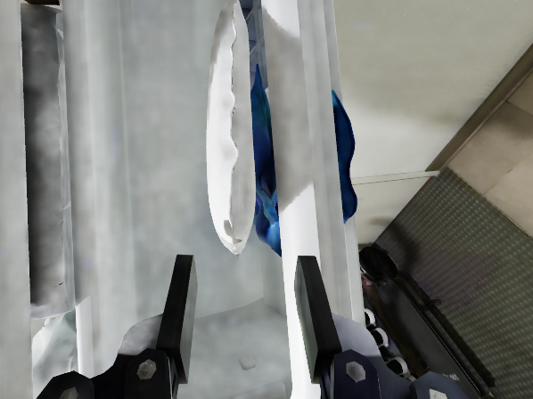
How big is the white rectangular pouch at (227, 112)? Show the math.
Real span ≈ 14.7 cm
Endpoints: (223, 7), (234, 254)
Apparent span = √((234 - 223)² + (254 - 7)²) = 247 px
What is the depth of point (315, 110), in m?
0.18
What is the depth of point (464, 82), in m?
1.00
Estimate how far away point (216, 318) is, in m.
0.29
